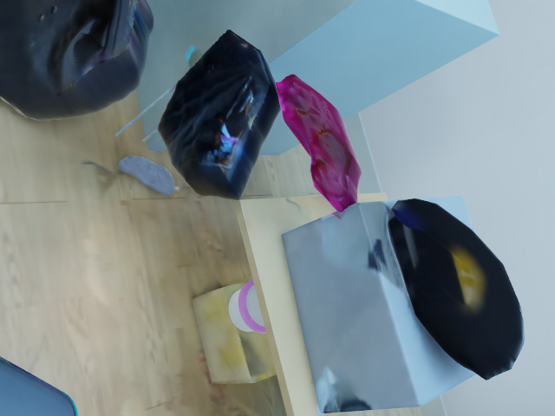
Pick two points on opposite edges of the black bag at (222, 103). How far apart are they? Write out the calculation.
Physical size ≈ 26.4 cm
Edge pixels: (176, 169), (260, 49)
Apparent size = √((260 - 176)² + (169 - 49)²) = 146 px
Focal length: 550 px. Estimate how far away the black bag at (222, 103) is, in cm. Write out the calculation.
Distance = focal length × physical size / apparent size = 550 × 26.4 / 146 = 99.5 cm
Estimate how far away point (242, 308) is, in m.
1.120
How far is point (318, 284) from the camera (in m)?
0.993
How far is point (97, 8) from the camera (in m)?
0.932
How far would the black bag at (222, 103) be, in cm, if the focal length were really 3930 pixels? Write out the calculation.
Distance = focal length × physical size / apparent size = 3930 × 26.4 / 146 = 710.6 cm
